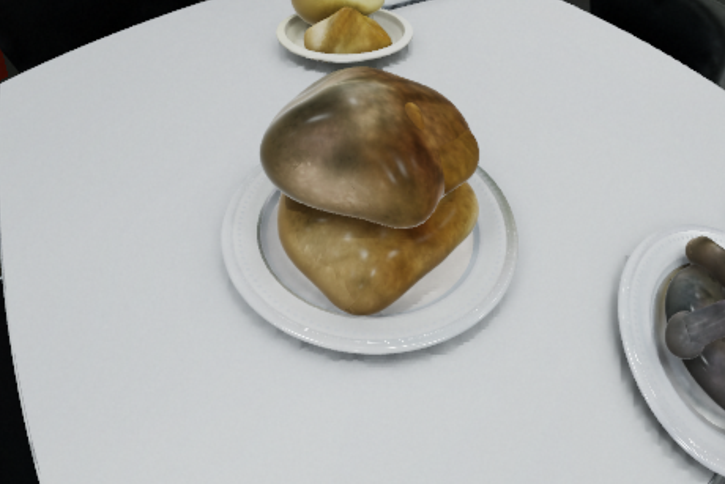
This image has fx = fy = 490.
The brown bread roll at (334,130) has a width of one hundred eight millimetres.
